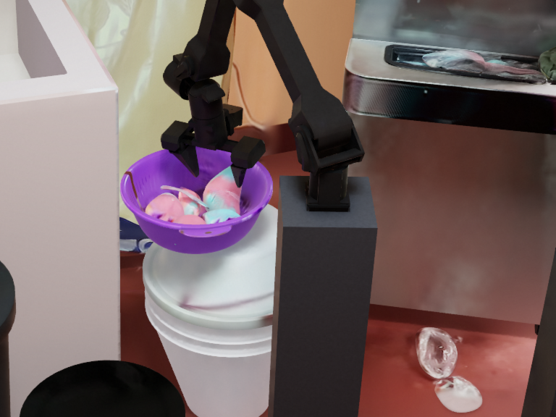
What's the straight distance from the surface at 49,172 over to the black tray at pixel 414,53, in cm? Return JSON.

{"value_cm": 76}

What's the straight distance from the surface at 350,295 over to the crumpled plastic bag at pixel 536,75, in cm? Return JSON.

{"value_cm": 61}

What's the straight distance from the surface at 289,404 over to the surface at 255,382, in cm? Return JSON.

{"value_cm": 35}

What's the straight distance from the surface at 143,224 over to the surface at 278,289, in cm? Return JSON.

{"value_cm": 35}

Please report the distance between the lens and the black tray at pixel 414,53. In cm, please. Return JSON.

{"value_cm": 230}

Less than 100 centimeters from the camera: is that where the surface at 289,404 is? Return JSON.

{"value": false}

Estimate how far from the lens the crumpled plastic bag at pixel 536,75 is. In cm, please. Return JSON.

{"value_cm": 221}

